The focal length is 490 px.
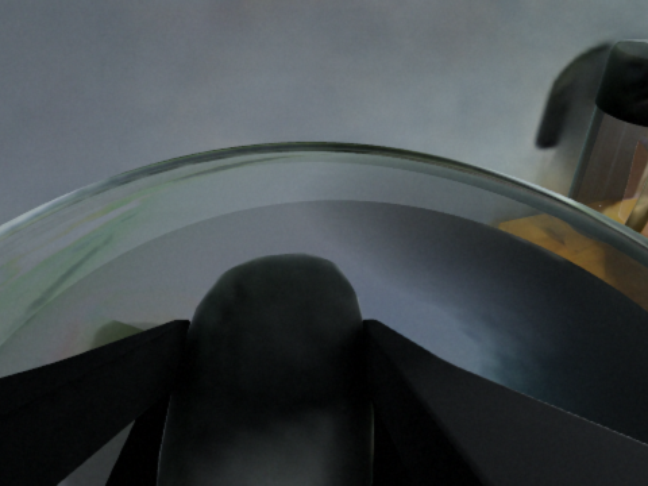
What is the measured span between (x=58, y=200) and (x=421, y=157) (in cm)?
15.9

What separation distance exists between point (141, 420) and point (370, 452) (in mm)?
38

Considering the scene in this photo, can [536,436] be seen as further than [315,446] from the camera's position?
No

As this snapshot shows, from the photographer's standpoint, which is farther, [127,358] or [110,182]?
[110,182]

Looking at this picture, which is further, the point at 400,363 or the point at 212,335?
the point at 212,335

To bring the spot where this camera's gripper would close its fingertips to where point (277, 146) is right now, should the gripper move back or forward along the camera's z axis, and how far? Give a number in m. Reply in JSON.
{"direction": "forward", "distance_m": 0.140}

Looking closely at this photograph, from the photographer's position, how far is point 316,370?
80mm

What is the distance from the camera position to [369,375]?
78 mm

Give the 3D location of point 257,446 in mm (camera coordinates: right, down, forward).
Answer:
(-10, 29, 71)

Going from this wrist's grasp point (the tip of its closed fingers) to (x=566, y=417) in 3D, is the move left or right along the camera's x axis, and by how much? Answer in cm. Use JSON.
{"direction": "right", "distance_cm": 2.9}

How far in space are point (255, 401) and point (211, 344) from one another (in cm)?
1.3

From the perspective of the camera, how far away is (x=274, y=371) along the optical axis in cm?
7.9

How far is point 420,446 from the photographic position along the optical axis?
0.046 metres

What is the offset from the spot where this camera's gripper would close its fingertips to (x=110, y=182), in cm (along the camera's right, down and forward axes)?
(-8.2, -4.6, 11.6)

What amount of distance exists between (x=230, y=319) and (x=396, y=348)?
0.032 metres

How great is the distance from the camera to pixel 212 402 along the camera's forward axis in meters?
0.075

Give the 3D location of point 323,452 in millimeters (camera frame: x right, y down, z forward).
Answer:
(0, 30, 71)

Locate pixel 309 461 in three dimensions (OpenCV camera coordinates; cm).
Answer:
(-0.2, 3.1, 7.0)

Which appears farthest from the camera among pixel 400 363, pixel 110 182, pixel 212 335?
pixel 110 182

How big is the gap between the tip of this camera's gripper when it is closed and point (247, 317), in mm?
13

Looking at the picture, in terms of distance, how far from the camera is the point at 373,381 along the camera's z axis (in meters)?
0.073

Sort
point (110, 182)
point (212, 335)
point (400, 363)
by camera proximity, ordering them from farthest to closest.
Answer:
point (110, 182), point (212, 335), point (400, 363)

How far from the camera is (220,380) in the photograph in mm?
78

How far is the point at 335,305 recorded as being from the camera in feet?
0.293

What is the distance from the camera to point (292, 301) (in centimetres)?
8.8

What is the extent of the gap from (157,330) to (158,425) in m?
0.016
